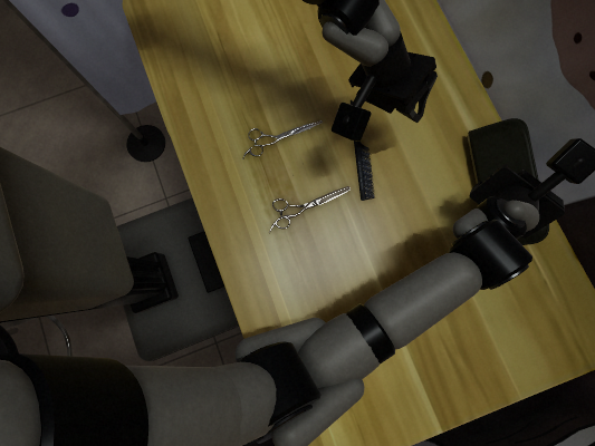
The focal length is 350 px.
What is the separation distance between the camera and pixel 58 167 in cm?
138.9

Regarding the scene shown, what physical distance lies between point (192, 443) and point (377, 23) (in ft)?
1.52

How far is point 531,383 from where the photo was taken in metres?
0.62

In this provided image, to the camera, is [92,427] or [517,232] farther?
[517,232]

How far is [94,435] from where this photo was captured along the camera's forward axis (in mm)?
155

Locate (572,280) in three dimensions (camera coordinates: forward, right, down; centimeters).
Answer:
(65.4, 48.0, 10.1)

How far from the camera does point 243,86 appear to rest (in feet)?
2.25

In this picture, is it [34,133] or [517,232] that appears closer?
[517,232]

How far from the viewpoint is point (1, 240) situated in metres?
0.25

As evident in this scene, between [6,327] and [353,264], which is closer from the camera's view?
[353,264]

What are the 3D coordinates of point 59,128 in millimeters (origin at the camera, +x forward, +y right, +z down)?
(1417, -998, -395)

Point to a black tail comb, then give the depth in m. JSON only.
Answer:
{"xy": [362, 148], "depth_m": 0.672}

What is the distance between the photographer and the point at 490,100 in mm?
706

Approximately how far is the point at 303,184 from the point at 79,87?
4.373 ft

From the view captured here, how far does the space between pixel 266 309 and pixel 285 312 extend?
34mm

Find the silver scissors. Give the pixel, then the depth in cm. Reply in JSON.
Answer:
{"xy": [300, 127], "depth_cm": 67.0}

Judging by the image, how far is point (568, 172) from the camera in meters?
0.46

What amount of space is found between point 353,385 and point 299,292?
26.8cm

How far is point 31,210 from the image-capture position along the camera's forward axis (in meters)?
0.34
